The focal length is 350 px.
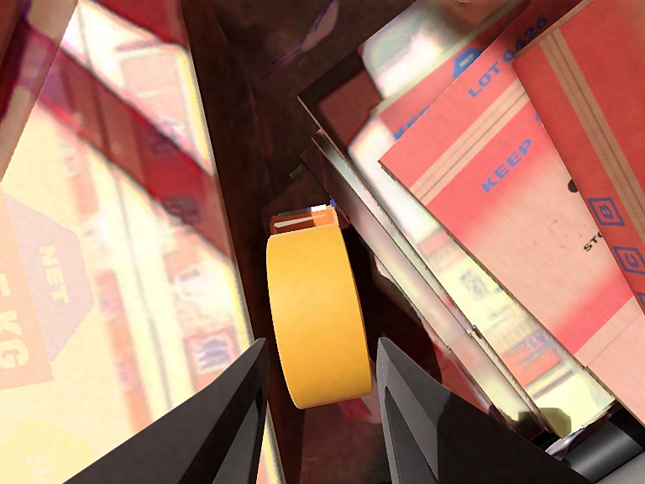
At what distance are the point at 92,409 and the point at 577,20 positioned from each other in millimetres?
404

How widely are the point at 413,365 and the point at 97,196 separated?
0.741ft

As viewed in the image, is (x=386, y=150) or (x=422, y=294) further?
(x=422, y=294)

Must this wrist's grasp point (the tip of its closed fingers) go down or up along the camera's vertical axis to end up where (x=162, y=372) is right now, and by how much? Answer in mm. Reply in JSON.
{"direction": "down", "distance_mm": 52}

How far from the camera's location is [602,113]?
0.239 metres

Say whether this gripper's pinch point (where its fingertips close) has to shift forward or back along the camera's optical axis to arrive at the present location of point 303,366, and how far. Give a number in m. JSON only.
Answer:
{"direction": "forward", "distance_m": 0.101}

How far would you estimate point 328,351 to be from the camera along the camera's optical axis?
0.214 metres

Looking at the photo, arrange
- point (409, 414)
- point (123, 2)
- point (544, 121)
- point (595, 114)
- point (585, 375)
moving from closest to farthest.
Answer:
point (409, 414) → point (123, 2) → point (595, 114) → point (544, 121) → point (585, 375)

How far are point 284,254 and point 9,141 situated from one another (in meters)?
0.187

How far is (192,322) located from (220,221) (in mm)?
70

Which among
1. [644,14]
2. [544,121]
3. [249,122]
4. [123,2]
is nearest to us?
[644,14]

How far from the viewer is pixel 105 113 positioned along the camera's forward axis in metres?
0.223

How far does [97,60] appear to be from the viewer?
22.0 cm

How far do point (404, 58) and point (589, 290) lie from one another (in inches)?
10.08

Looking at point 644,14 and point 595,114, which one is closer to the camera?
point 644,14

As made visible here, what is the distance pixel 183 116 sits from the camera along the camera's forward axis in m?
0.223

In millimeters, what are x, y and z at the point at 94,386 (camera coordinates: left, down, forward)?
(154, 98, 238)

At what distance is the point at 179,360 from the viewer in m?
0.237

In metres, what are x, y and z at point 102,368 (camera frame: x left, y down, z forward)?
(0.148, 0.085, 0.237)

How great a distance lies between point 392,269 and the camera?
37.3 cm

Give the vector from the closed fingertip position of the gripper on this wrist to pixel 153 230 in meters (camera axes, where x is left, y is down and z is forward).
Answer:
(0.110, -0.044, 0.115)

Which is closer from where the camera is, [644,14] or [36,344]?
[644,14]

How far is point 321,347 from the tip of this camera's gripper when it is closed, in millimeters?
103

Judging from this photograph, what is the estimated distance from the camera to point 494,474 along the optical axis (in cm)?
5.0

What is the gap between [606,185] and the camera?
0.269m

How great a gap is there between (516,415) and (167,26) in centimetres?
47.5

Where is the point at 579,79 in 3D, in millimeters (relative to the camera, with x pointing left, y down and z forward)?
(-176, -111, 241)
